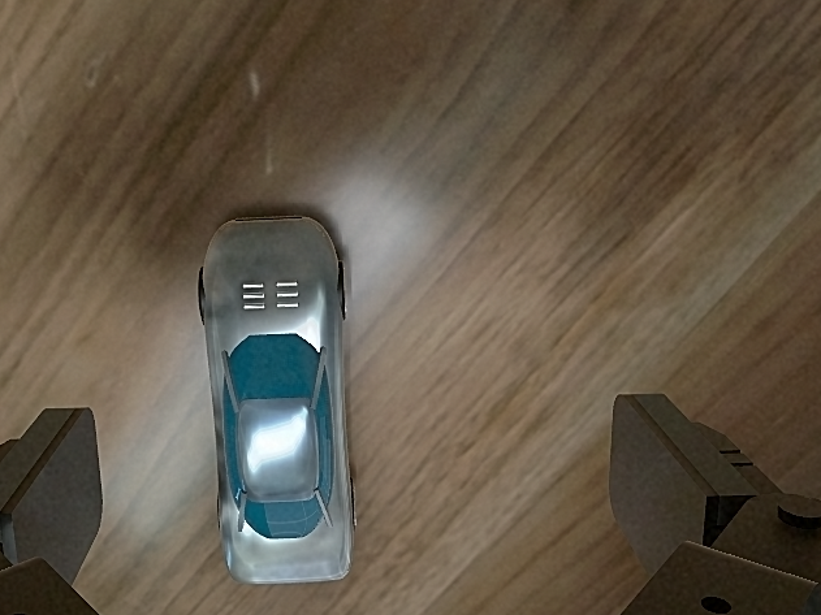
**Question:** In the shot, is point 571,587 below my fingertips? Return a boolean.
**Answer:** True

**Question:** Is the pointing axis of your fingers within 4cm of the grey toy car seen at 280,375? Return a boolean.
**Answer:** True

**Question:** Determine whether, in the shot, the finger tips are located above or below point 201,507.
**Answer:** Above

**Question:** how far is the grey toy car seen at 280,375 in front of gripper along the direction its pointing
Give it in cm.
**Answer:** About 4.2cm

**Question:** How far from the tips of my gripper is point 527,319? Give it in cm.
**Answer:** About 7.4cm

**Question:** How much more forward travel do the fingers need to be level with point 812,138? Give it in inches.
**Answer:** About 2.4in

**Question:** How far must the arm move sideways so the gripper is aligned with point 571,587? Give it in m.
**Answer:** Right: 0.058m

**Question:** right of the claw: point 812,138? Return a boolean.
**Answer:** True

